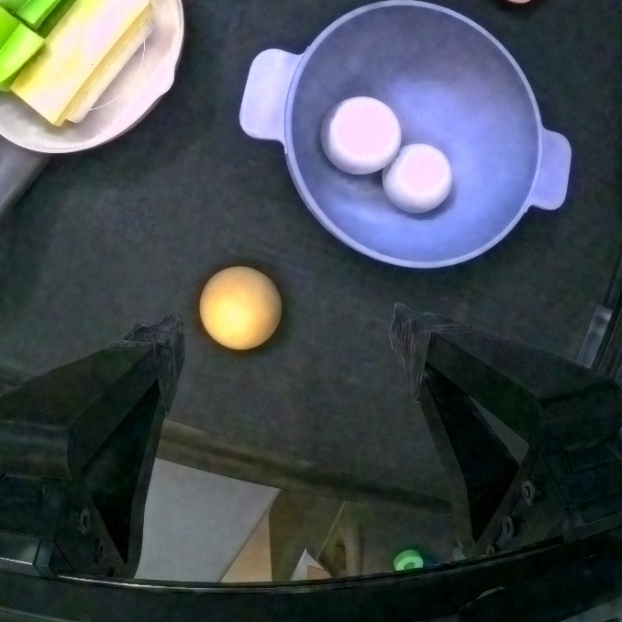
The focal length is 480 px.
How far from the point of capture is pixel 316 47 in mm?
173

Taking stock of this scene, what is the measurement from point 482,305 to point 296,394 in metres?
0.119

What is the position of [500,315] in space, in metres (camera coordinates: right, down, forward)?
(0.113, 0.004, 0.272)

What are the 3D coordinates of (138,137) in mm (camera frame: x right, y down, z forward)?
(-89, -90, 225)

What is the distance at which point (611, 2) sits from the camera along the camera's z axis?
0.233 meters

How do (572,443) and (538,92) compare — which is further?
(538,92)

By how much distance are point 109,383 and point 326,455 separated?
0.210 m

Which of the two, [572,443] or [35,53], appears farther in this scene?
[35,53]

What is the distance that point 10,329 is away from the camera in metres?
0.240

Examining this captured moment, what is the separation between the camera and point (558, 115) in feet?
0.813

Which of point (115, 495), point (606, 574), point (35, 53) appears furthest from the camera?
point (35, 53)

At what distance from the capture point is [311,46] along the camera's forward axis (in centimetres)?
17.3

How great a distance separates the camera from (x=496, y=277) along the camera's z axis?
0.266m

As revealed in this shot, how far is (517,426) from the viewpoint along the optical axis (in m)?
0.084

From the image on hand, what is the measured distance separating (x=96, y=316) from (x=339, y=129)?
0.529 feet

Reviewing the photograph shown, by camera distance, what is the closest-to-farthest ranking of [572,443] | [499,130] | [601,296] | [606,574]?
1. [606,574]
2. [572,443]
3. [499,130]
4. [601,296]

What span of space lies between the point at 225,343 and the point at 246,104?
0.113m

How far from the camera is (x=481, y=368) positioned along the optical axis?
0.319ft

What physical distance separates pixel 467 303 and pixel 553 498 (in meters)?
0.205

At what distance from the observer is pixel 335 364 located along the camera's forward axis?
0.874ft

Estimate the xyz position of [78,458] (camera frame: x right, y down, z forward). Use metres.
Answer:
(-0.039, 0.026, 0.073)

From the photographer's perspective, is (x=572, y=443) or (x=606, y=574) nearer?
(x=606, y=574)

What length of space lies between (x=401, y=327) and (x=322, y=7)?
7.28 inches
